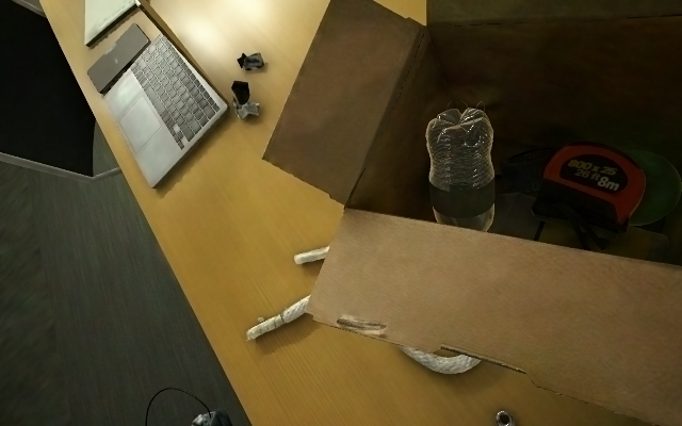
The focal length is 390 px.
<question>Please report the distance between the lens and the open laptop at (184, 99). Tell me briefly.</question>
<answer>0.750 m or so.</answer>
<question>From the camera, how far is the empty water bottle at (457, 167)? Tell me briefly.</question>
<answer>The empty water bottle at (457, 167) sits about 0.364 m away.</answer>
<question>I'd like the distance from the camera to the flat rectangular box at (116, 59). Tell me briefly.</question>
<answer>Maybe 0.891 m.</answer>
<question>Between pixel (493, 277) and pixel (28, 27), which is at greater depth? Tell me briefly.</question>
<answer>Pixel (28, 27) lies farther out.</answer>
